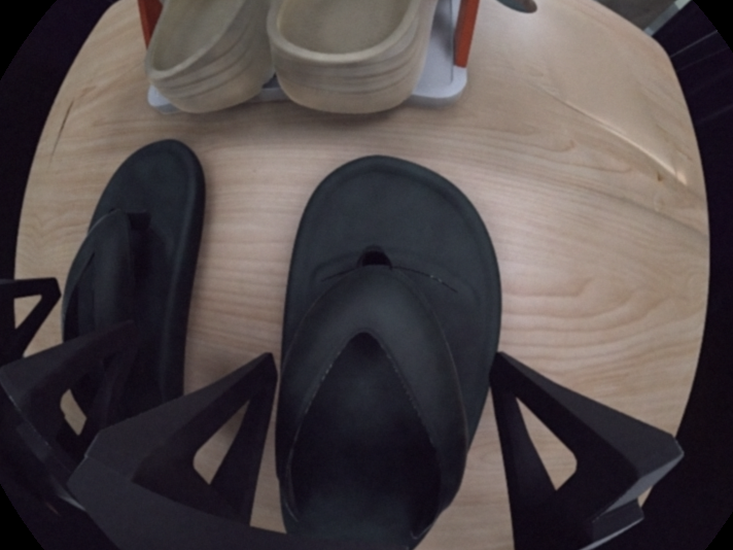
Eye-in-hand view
Estimate the distance between the camera and the spot at 391,201. A rough figure will do.
=> 15 centimetres from the camera.
please estimate depth for the spot at 429,266
A rough figure will do.
=> About 14 centimetres from the camera.
Estimate how far the black flip flop located at 418,247 lies from the spot at 429,266 in the physical scene. A rough figure will do.
=> That's roughly 1 centimetre.
Depth of the black flip flop located at 418,247 from the viewer? A rough figure will do.
=> About 15 centimetres from the camera.
distance from camera to the spot at 126,389? A rough figure will do.
=> Roughly 11 centimetres from the viewpoint.
Need depth of the spot at 274,72 from the camera. A rough figure will do.
=> The spot at 274,72 sits about 15 centimetres away.
Is it the case that the spot at 488,236 is closer to the camera than the spot at 439,506?
=> nope
